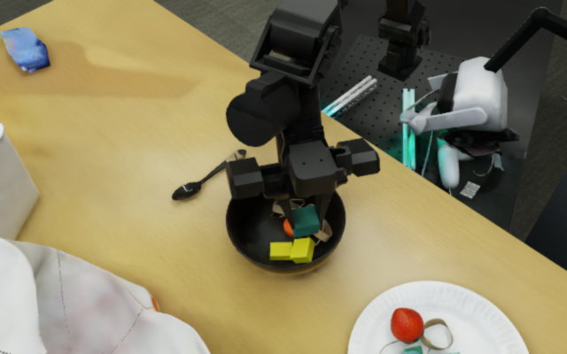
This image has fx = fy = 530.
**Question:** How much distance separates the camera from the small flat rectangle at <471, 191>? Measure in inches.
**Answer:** about 41.1 inches

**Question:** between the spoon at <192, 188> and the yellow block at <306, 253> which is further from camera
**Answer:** the spoon

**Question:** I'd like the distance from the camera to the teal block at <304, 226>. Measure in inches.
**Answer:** about 27.4 inches

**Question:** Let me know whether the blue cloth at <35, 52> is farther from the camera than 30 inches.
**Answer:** yes

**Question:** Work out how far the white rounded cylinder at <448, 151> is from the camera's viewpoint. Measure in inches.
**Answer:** about 39.3 inches

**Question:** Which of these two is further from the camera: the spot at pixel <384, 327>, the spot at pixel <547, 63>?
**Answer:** the spot at pixel <547, 63>

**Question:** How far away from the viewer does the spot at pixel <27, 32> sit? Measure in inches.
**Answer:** about 45.3 inches

